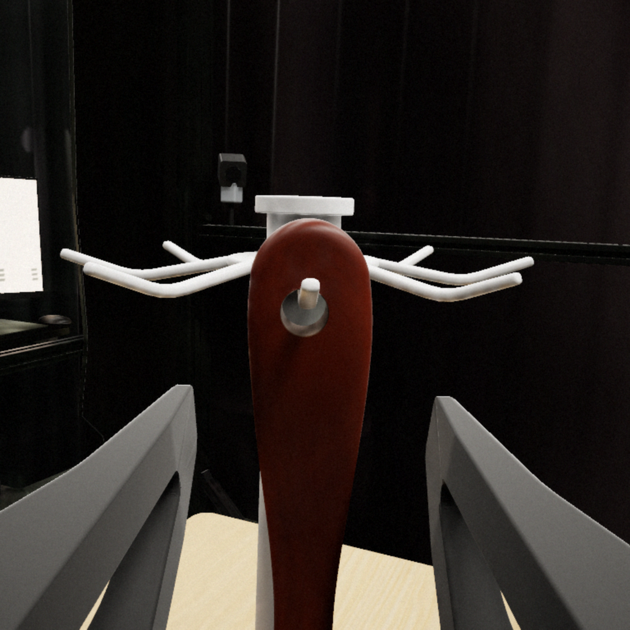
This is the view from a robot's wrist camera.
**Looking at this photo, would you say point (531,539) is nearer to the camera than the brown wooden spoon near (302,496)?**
yes

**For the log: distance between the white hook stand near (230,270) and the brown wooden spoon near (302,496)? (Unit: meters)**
They're about 0.05m apart.

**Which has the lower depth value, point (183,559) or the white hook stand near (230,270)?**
The white hook stand near (230,270), by the look of it.

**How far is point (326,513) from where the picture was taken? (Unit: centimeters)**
It's 14cm away.

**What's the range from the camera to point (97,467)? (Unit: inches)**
3in from the camera.

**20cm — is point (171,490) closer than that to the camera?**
yes

